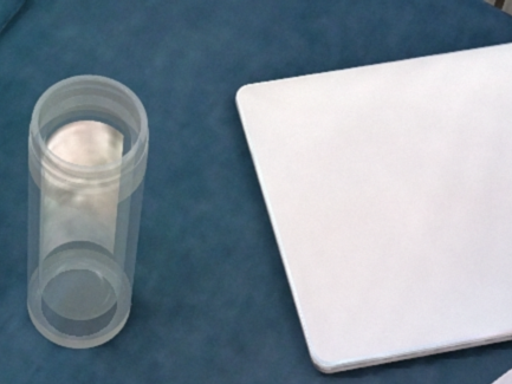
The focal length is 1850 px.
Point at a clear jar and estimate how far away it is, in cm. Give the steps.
Location: (78, 259)
Edge pixels: (28, 210), (140, 212)
Span in the image = √((140 - 28)² + (212 - 210)²) = 112 px
Actual span ≈ 6.1 cm
Distance from the camera = focal length · actual span / span in the image = 1850 · 6.1 / 112 = 100.8 cm
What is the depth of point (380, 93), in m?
1.192
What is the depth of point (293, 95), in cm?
118.8
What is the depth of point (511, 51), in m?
1.215
